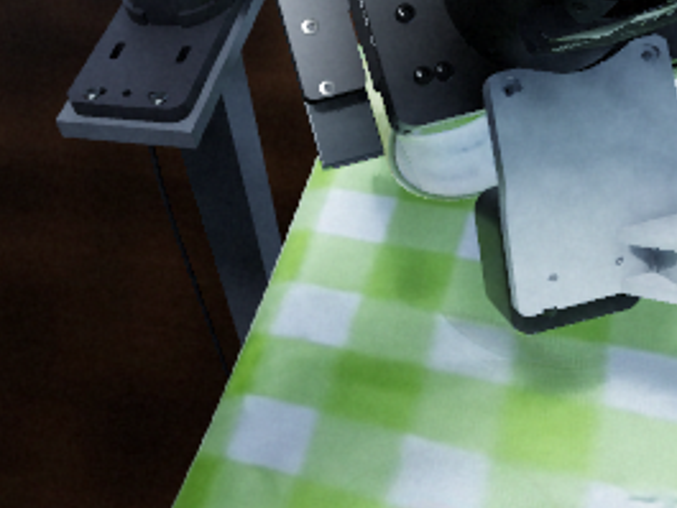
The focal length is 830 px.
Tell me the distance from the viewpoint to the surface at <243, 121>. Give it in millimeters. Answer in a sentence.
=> It's roughly 566 millimetres from the lens.
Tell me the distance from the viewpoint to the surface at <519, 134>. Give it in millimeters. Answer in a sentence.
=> It's roughly 231 millimetres from the lens.
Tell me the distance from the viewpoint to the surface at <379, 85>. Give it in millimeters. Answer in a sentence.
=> It's roughly 249 millimetres from the lens.
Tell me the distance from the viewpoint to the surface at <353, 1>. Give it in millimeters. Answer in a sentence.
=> It's roughly 251 millimetres from the lens.
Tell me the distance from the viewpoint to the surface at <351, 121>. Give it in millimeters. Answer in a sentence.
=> It's roughly 263 millimetres from the lens.
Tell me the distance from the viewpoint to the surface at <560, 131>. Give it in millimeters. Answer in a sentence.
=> It's roughly 232 millimetres from the lens.
